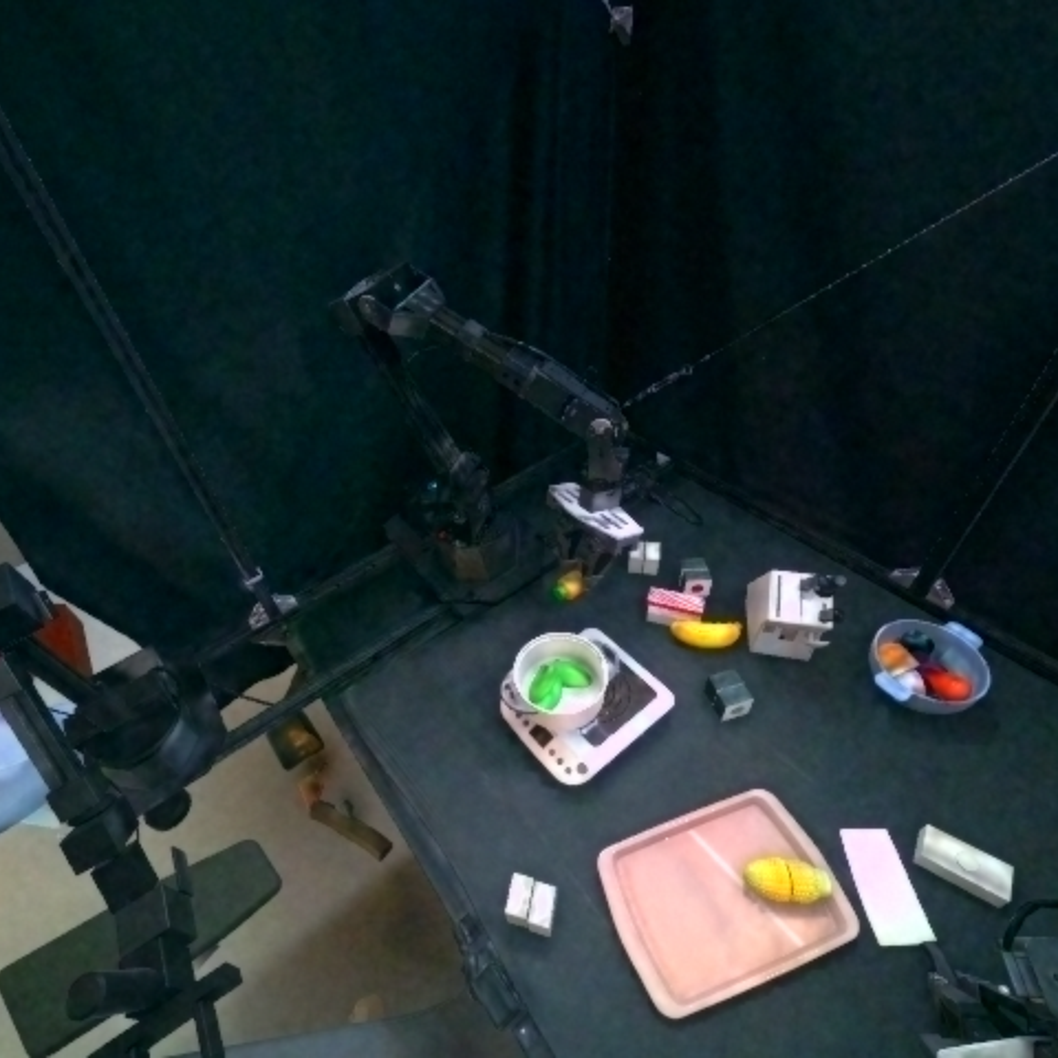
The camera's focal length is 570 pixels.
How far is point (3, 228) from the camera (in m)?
0.527
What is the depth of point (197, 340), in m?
0.648
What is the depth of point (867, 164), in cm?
63.9
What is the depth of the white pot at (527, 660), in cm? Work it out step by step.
Actual span ≈ 12.1 cm
Edge pixels: (538, 723), (581, 637)
Span in pixels = √((581 - 538)² + (723 - 637)²) = 96 px
Distance from the camera = focal length · actual span / span in pixels = 570 · 12.1 / 96 = 71.8 cm
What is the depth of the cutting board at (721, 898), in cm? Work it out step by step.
Actual span ≈ 22.8 cm
Edge pixels: (622, 943), (821, 854)
Span in pixels = √((821 - 622)² + (943 - 854)²) = 218 px
Distance from the camera = focal length · actual span / span in pixels = 570 · 22.8 / 218 = 59.6 cm
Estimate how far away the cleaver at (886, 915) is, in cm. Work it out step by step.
Actual span ≈ 5.4 cm
Edge pixels: (870, 923), (918, 901)
Span in pixels = √((918 - 870)² + (923 - 901)²) = 53 px
Distance from the camera = focal length · actual span / span in pixels = 570 · 5.4 / 53 = 58.1 cm
